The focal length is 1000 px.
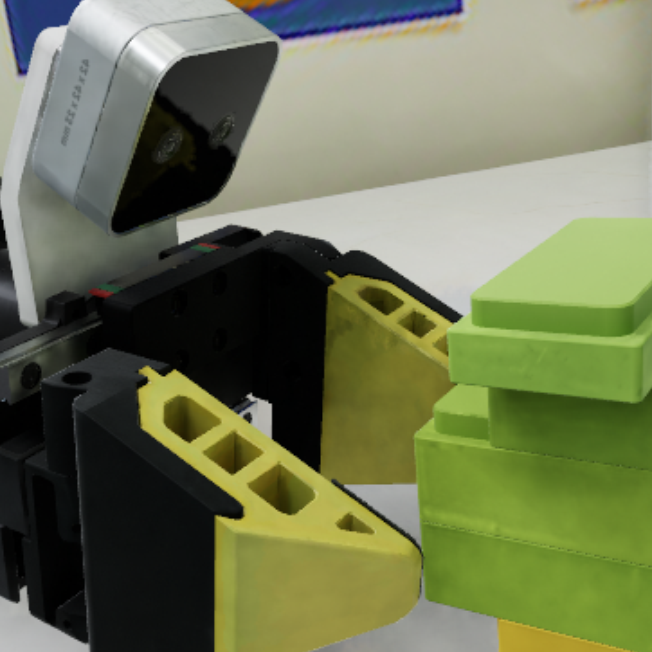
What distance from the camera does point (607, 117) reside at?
3.439ft

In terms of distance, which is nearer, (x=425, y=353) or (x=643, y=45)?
(x=425, y=353)

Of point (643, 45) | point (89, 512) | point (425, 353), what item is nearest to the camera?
point (89, 512)

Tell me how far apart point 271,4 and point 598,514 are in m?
0.798

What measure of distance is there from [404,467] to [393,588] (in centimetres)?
7.1

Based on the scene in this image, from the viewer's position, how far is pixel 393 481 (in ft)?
0.833

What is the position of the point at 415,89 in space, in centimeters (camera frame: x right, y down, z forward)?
(8.3, -22.3, 97.3)

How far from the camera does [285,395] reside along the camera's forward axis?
0.870 ft

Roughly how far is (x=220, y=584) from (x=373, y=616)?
0.030m

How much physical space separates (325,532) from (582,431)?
0.161 ft

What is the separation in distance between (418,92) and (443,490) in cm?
81.8

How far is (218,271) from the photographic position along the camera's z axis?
0.788 ft

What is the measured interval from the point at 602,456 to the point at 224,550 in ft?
0.226

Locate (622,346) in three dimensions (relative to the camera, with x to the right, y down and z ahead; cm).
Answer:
(4.5, 0.3, 15.5)

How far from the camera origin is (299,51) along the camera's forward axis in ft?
3.044

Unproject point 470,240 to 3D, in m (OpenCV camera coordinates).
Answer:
(0.096, -0.056, 0.679)

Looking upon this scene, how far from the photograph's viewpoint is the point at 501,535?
0.196 m

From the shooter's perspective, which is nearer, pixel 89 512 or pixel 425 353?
pixel 89 512

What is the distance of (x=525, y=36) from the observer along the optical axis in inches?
39.22

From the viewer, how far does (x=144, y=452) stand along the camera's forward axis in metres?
0.174

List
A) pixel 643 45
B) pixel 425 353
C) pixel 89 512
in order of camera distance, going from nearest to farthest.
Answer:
pixel 89 512 < pixel 425 353 < pixel 643 45

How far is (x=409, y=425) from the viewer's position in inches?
9.68
